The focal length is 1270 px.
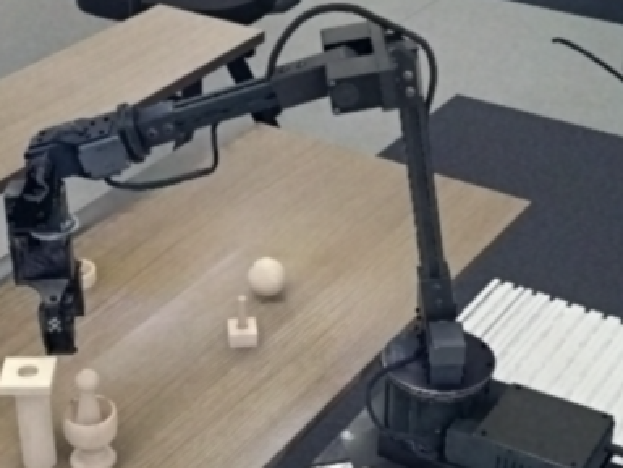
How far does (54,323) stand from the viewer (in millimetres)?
1036

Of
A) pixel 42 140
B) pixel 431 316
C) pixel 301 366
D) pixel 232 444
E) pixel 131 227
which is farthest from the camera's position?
pixel 131 227

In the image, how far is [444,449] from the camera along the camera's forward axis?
3.673 ft

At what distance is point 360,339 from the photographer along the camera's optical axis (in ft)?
4.285

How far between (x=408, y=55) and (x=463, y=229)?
570mm

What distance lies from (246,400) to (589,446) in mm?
327

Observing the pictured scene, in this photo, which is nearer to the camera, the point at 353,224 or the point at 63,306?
the point at 63,306

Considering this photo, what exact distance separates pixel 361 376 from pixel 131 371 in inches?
8.95

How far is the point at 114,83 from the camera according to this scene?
4.981 ft

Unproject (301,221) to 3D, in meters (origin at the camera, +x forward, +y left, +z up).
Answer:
(1.514, 0.012, 0.015)

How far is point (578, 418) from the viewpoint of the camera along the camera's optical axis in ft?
3.609

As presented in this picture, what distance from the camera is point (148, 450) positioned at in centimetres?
114.4

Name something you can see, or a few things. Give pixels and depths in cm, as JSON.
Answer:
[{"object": "wooden cup", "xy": [96, 442], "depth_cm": 109.2}, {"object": "pale wooden cylinder", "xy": [26, 407], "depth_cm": 107.9}, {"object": "square tile", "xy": [44, 368], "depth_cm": 108.3}]

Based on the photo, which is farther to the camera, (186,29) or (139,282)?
(186,29)

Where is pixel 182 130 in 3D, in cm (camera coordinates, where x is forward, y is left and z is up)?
(99.3, 10.1, 8.1)

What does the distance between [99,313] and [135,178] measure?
0.309 metres

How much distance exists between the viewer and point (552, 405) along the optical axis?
3.660ft

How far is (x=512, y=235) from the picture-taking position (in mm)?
2923
